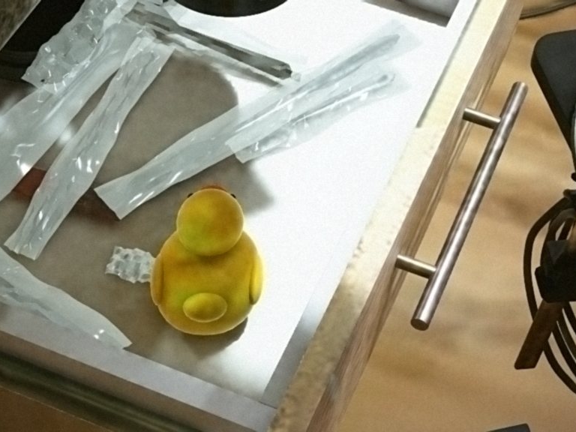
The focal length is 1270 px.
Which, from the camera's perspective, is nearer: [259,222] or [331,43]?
[259,222]

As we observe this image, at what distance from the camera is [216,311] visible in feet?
2.307

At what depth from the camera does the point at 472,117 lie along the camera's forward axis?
80.4 cm

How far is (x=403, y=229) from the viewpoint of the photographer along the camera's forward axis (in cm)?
71.5

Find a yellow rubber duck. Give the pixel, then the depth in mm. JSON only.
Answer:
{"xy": [228, 268], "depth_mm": 725}

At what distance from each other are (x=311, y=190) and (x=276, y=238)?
0.147 feet

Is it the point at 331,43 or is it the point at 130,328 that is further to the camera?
the point at 331,43

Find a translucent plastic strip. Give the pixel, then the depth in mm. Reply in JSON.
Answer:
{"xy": [55, 197], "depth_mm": 793}

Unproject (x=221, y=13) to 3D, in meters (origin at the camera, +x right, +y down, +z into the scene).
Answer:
(-0.039, -0.120, 0.751)

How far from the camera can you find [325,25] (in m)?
0.913

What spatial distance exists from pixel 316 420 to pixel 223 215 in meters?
0.138

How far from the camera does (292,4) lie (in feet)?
3.034

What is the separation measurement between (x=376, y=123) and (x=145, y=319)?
21.7cm

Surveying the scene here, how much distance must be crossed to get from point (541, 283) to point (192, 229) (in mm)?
272

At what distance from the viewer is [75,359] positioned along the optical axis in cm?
67.3

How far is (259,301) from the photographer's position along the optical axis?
0.764 metres

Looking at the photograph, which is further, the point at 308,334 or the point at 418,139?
the point at 418,139

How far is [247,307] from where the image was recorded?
730 mm

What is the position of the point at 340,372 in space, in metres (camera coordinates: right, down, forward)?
(0.028, 0.083, 0.669)
